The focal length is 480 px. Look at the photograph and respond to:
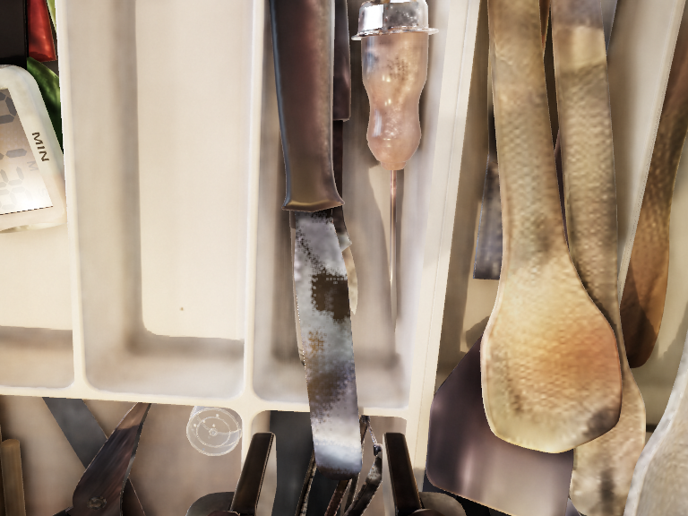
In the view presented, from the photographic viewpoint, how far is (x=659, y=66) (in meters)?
0.23

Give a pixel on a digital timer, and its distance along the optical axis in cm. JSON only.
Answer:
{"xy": [11, 171], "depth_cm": 25.7}

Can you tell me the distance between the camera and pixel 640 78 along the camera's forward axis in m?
0.24

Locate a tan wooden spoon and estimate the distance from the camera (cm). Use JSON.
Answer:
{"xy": [524, 391], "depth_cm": 25.2}

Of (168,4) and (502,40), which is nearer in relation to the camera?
(502,40)

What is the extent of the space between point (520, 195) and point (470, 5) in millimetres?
93

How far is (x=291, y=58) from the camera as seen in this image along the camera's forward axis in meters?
0.23

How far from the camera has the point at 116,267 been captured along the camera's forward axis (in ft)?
0.91

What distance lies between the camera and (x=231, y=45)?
26.3 cm

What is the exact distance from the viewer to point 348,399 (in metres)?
0.26

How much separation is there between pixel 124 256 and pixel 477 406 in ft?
0.72

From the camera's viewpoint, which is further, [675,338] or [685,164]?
[675,338]

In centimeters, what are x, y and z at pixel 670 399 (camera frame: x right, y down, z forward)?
(17.4, 7.6, 25.6)

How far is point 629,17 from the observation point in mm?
251

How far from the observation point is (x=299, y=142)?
23.3cm

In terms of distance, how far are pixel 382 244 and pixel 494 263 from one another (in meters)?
0.07

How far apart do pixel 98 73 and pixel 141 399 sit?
0.17 meters

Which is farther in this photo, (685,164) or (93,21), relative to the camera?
(685,164)

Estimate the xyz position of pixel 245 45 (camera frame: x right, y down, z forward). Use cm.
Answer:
(-5.5, -11.8, 26.3)
